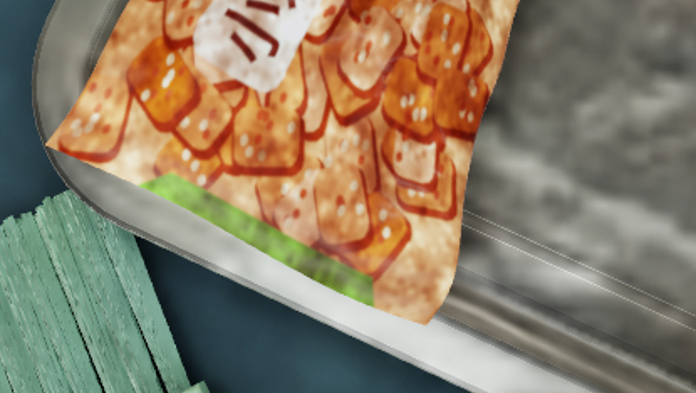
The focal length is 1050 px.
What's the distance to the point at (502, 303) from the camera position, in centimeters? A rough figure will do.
roughly 27cm

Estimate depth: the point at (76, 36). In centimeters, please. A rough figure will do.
roughly 26cm

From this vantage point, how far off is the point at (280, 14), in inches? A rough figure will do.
roughly 9in

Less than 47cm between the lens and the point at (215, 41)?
yep

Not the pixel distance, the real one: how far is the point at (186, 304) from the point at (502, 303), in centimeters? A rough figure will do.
roughly 8cm

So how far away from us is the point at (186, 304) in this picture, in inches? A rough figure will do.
roughly 11in

